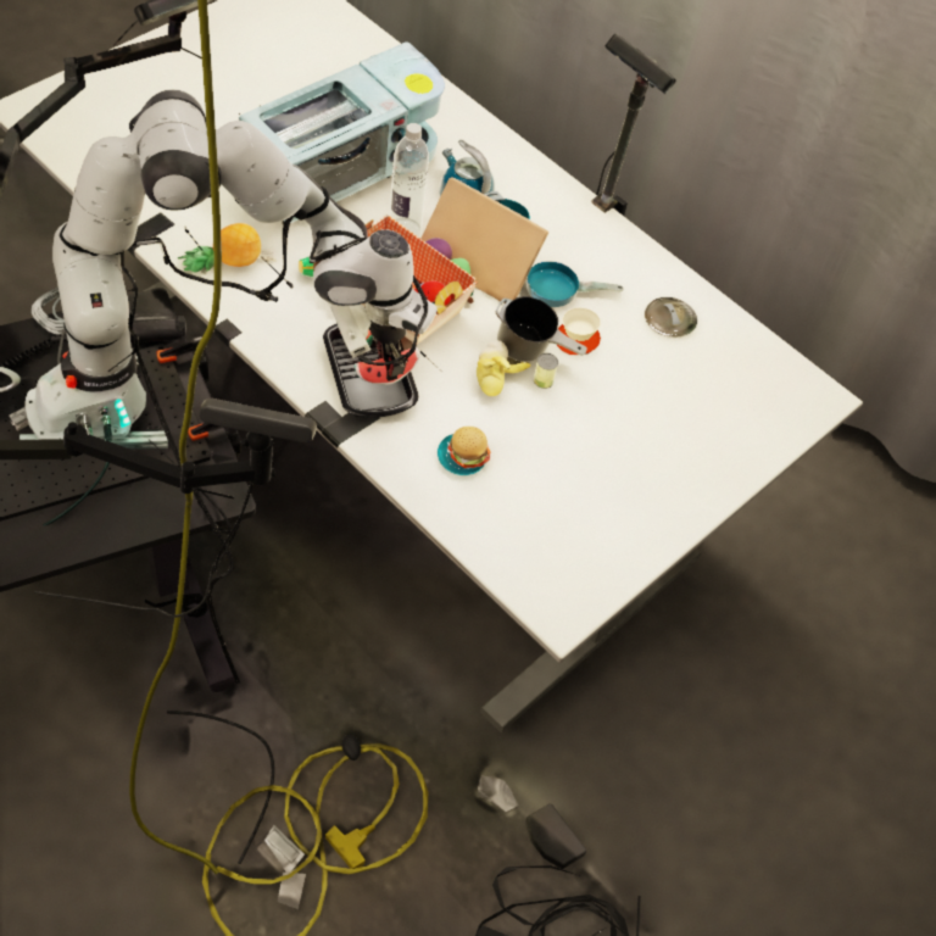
- How far away from the viewer does the yellow cord at pixel (216,230) sit?
- 1.80 m.
- Determine whether the toy hamburger at pixel (473,441) is narrower than 0.04 m. Yes or no?
- No.
- In this picture, how far from the camera is the cream bowl at pixel (575,326)?
- 2.93 m.
- Say the depth of the blue pan at pixel (553,276).
- 3.01 m.
